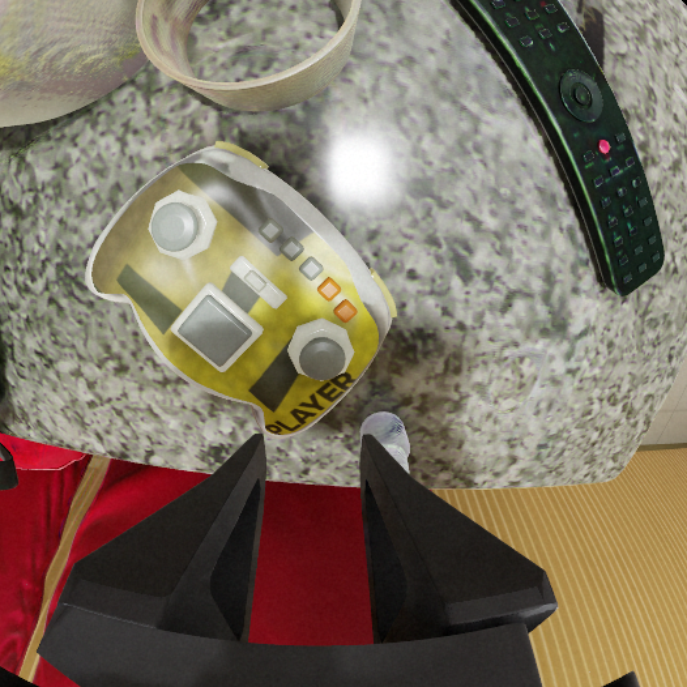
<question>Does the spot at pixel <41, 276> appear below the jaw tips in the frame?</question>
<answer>No.</answer>
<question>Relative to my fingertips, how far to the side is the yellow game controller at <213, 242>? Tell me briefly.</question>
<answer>Probably 4.0 cm left.</answer>
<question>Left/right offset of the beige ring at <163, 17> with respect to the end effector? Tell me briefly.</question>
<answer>Roughly 6.2 cm left for the beige ring at <163, 17>.</answer>
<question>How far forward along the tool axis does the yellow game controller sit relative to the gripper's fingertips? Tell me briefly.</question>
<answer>Estimated 5.3 cm.</answer>
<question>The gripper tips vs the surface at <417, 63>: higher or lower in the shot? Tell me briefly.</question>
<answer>The gripper tips are lower in the shot.</answer>
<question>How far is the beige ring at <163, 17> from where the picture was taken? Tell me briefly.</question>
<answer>Maybe 8.8 cm.</answer>
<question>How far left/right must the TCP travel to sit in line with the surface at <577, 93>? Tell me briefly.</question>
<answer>That's 12.3 cm right.</answer>
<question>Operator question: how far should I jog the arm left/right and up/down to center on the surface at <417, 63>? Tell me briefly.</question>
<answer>The move is 4.7 cm right and 14.3 cm up.</answer>
